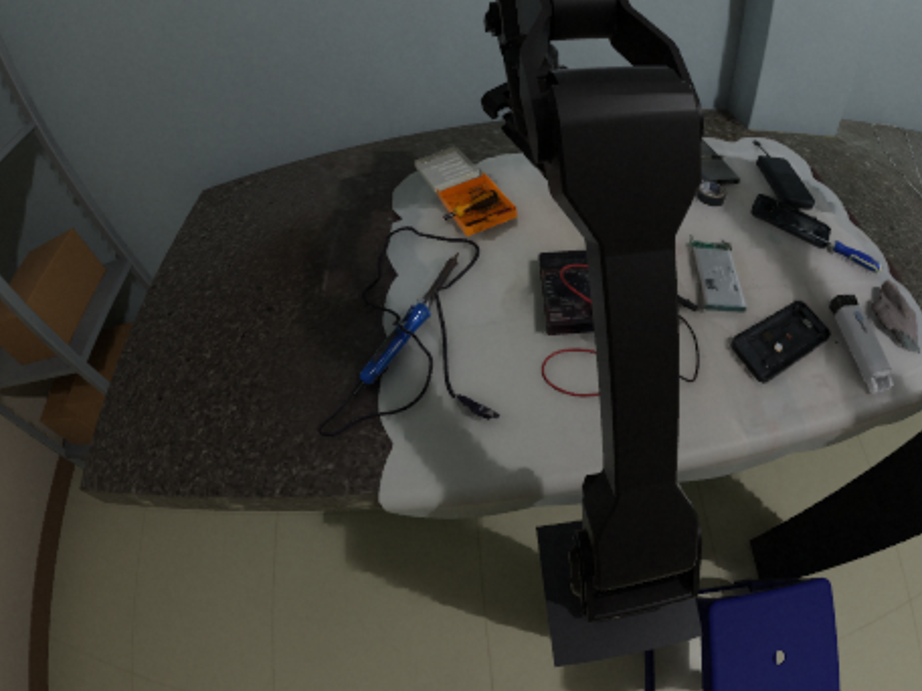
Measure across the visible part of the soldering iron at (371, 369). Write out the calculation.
True size ~ 9.9 cm
Edges: (352, 395), (403, 331)
Apparent size = sqrt((403 - 352)**2 + (395 - 331)**2) = 82 px
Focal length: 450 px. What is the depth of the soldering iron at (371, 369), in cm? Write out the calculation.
Depth = focal length * true size / apparent size = 450 * 9.9 / 82 = 54.3 cm
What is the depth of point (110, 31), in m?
0.510
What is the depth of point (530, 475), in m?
0.443
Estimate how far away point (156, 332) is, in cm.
62.0
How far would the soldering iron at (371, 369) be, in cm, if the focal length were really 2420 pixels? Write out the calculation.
Depth = focal length * true size / apparent size = 2420 * 9.9 / 82 = 292.2 cm
